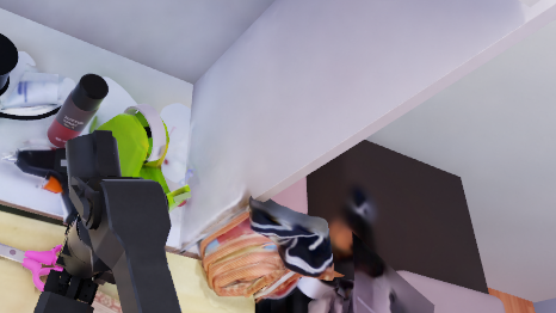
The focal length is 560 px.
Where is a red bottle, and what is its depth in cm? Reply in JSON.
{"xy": [93, 96], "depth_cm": 71.9}
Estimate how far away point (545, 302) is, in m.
2.024
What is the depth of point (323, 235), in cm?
73.8
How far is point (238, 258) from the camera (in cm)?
77.1
